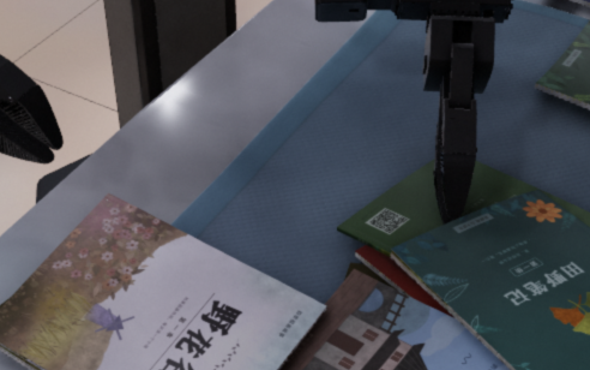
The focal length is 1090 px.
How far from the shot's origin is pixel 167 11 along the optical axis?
4.388ft

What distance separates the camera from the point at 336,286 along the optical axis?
92.4 centimetres

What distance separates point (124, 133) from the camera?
3.589ft

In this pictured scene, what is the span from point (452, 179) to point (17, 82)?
14.53 inches

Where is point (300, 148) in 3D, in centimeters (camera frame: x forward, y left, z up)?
(106.3, -0.5, 3.6)

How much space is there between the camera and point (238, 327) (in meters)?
0.855

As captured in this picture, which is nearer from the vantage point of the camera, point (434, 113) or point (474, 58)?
point (474, 58)

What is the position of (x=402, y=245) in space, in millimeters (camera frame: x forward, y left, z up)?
(911, -89, -51)

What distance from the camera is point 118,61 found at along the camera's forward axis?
1.421 metres

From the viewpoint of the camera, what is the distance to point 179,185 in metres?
1.035

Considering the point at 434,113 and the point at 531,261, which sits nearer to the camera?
the point at 531,261

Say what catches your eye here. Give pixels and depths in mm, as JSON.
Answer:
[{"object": "white book", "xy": [191, 368], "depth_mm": 827}]

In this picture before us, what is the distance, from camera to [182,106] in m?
1.128

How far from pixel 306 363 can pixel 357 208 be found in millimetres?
199

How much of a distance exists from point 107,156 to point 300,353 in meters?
0.327

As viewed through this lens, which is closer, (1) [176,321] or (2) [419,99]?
(1) [176,321]

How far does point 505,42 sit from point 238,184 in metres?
0.369

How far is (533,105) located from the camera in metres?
1.116
